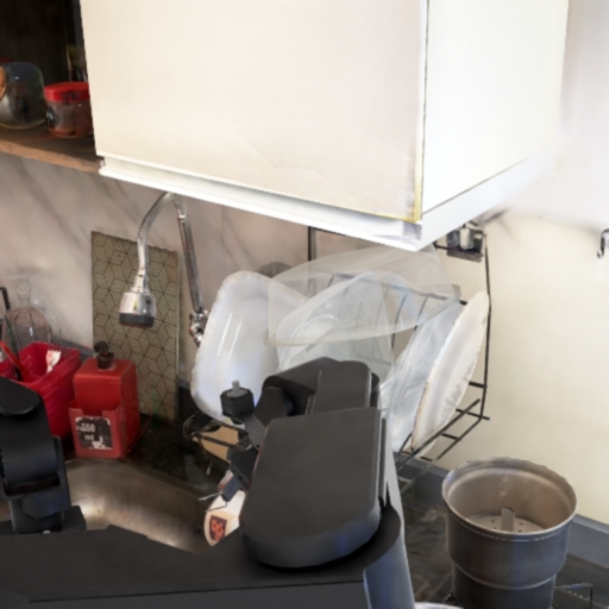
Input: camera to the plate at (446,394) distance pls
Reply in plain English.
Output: From the look of it, the plate at (446,394) is 110.3 cm from the camera.
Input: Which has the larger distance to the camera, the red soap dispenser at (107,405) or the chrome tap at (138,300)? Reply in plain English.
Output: When the red soap dispenser at (107,405) and the chrome tap at (138,300) are compared by camera distance, the farther is the red soap dispenser.
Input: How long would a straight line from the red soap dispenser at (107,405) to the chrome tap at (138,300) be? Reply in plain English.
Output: In the real scene, the red soap dispenser at (107,405) and the chrome tap at (138,300) are separated by 27.9 cm, point to point.
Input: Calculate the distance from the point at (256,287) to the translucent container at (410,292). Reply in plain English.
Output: From the point at (256,287) to the translucent container at (410,292) it is 23.3 cm.
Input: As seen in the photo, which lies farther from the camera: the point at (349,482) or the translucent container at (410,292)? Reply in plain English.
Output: Between the point at (349,482) and the translucent container at (410,292), the greater distance from the camera belongs to the translucent container at (410,292).
